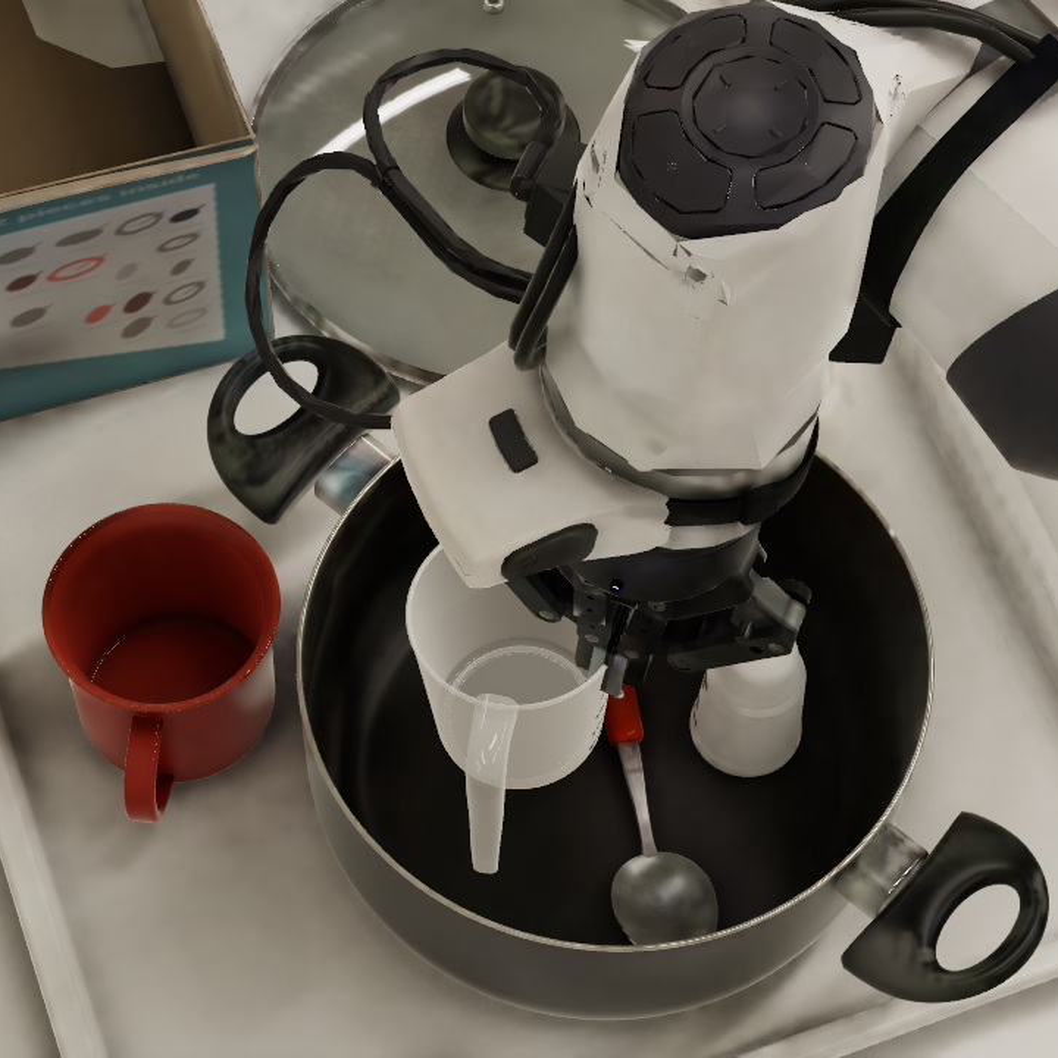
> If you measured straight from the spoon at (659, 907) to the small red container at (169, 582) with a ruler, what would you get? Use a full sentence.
The 3D distance between the spoon at (659, 907) and the small red container at (169, 582) comes to 0.240 metres.
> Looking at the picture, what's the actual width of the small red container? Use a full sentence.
A gripper closing on the small red container needs an opening of about 0.090 metres.
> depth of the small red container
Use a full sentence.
From the viewpoint of this photo, the small red container is 1.200 metres away.
